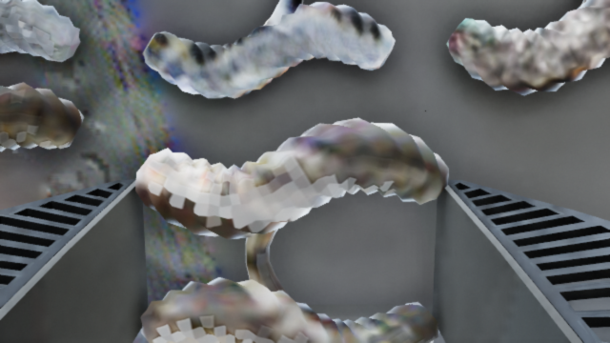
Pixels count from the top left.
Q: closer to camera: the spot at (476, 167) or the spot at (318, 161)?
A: The spot at (318, 161)
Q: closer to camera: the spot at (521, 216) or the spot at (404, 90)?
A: The spot at (521, 216)
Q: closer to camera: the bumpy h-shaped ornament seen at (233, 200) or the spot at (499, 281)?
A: The spot at (499, 281)
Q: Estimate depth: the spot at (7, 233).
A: 94 mm
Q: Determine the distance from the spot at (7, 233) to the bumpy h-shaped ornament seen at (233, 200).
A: 35 mm
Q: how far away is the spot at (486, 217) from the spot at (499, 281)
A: 16 mm
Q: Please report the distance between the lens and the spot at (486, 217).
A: 100 mm
